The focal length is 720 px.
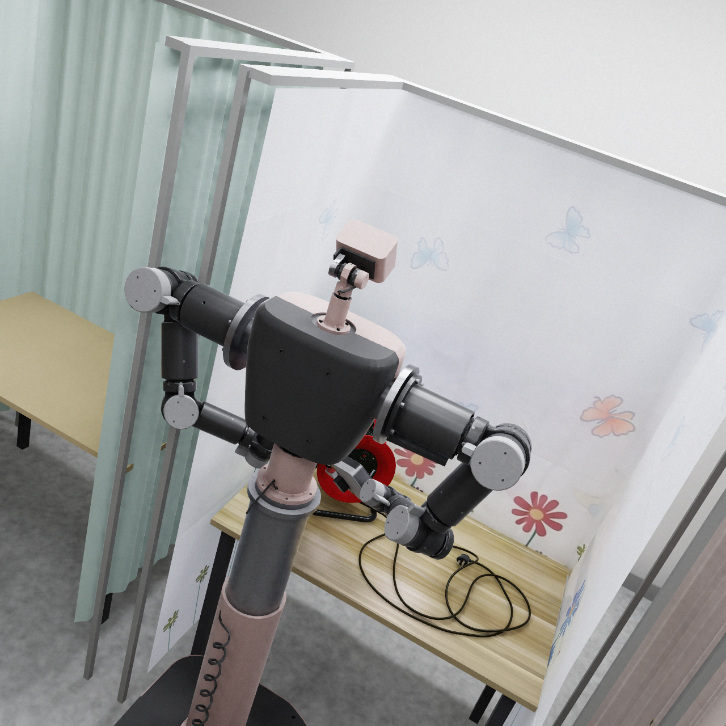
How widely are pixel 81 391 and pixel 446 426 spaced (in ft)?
5.047

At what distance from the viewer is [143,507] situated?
7.610 ft

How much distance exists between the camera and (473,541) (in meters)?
2.303

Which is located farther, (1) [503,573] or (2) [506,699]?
(1) [503,573]

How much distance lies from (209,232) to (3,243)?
1510 mm

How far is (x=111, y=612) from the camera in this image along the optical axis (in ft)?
8.437

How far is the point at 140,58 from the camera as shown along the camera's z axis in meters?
2.360

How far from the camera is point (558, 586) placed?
223.2 centimetres

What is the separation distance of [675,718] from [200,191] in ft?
5.329

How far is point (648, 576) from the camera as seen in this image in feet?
7.388

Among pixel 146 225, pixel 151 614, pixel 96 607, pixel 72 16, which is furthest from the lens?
pixel 151 614

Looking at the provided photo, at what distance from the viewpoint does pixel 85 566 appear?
85.55 inches

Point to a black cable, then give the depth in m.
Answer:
(463, 564), 2.176 m

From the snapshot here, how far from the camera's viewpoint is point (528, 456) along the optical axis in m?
1.327

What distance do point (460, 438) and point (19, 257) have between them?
2144 millimetres

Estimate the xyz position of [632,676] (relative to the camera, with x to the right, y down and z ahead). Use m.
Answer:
(0.800, 0.930, 2.131)

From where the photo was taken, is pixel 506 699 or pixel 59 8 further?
pixel 59 8

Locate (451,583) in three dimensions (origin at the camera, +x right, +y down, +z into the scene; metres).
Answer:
(0.258, 0.647, 2.103)
